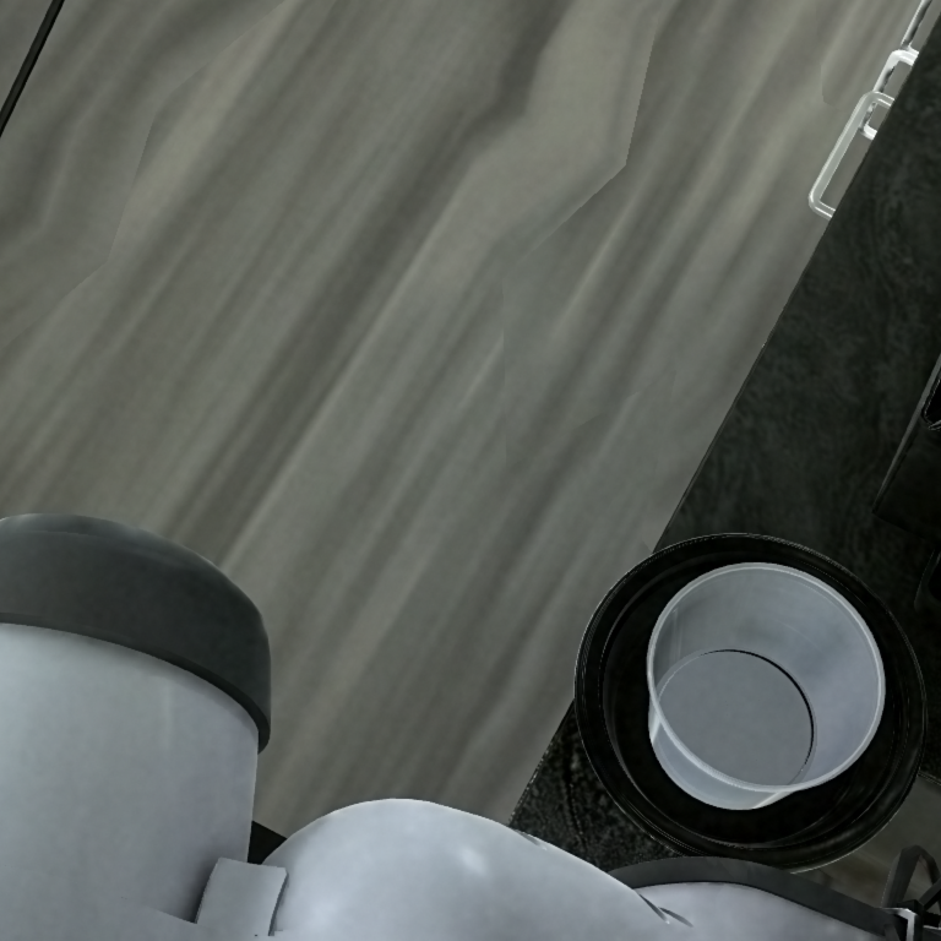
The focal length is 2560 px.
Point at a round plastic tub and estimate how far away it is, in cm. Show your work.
Pixel: (711, 700)
Opposite edges: (763, 562), (769, 803)
Size in pixels = sqrt((769 - 763)^2 + (803 - 562)^2) = 241 px
Physical size ≈ 11.8 cm
Distance from the camera = focal length * physical size / size in pixels = 2560 * 11.8 / 241 = 125.3 cm
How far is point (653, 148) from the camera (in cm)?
247.4
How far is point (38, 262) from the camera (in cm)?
232.3
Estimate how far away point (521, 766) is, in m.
2.191
